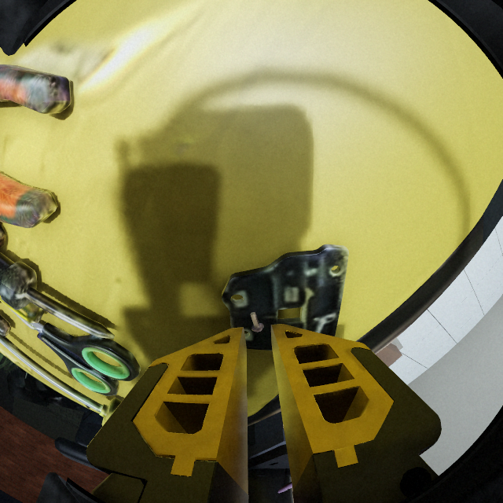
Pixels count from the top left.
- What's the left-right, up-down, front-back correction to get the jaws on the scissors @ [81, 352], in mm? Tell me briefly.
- It's 100 millimeters to the left, 29 millimeters down and 6 millimeters forward.
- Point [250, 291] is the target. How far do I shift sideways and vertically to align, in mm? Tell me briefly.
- About 3 millimeters to the left and 15 millimeters up.
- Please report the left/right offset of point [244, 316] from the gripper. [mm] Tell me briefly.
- Roughly 5 millimeters to the left for point [244, 316].
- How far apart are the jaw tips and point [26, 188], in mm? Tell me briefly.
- Point [26, 188] is 112 millimeters away.
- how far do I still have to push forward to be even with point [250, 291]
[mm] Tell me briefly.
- Point [250, 291] is 9 millimeters ahead.
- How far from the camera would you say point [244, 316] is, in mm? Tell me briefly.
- Approximately 101 millimeters.
